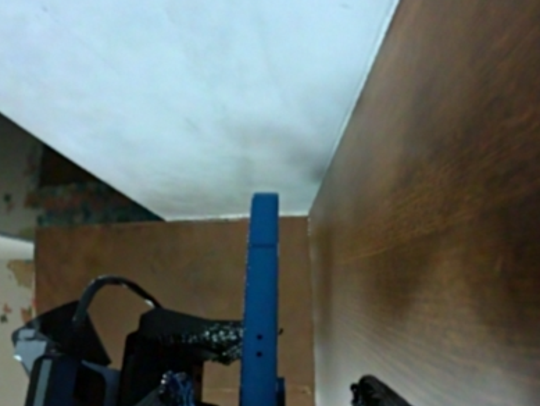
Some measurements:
Question: Roughly how much farther back than the phone at (268, 396) is the spot at (154, 373)? Measure in cm. Use a full sentence.
Answer: The extra depth of the spot at (154, 373) over the phone at (268, 396) is 13.7 cm.

Question: Guess how far the spot at (195, 250) is from the lens. Measure in cm. Use a full sentence.
Answer: The picture puts the spot at (195, 250) at a depth of 89.8 cm.

Question: What's nearer the camera in this picture, the spot at (0, 11) or the spot at (288, 333)? Use a full sentence.
Answer: Of the spot at (288, 333) and the spot at (0, 11), the one nearer the lens is the spot at (0, 11).

Question: I'd like the distance from the camera to the spot at (106, 120). Measure in cm. Use a full sentence.
Answer: Along the camera's viewing axis, the spot at (106, 120) is 36.8 cm out.

Question: how far away is the spot at (462, 373) from the camera in this shot
Measure in cm. Use a full sentence.
Answer: The spot at (462, 373) lies at roughly 14.4 cm from the camera.

Question: Is it more than 30 cm from the camera to the spot at (20, 131)? (yes/no)
Answer: Yes.

